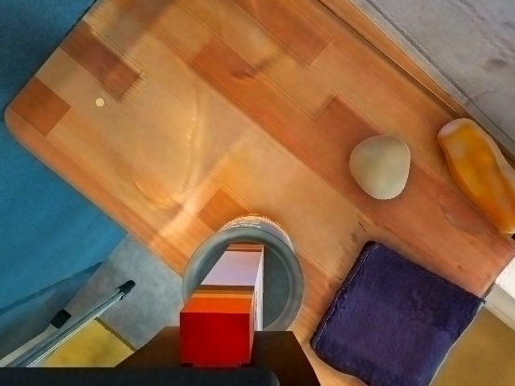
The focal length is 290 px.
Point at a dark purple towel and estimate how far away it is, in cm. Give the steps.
Pixel: (397, 358)
Edges: (361, 381), (424, 267)
Size in pixels = sqrt((424 - 361)^2 + (381 - 267)^2) = 130 px
Real size ≈ 10.4 cm
Distance = focal length * real size / size in pixels = 290 * 10.4 / 130 = 23.2 cm
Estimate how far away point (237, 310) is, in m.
0.069
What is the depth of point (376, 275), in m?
0.227
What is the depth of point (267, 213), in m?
0.235
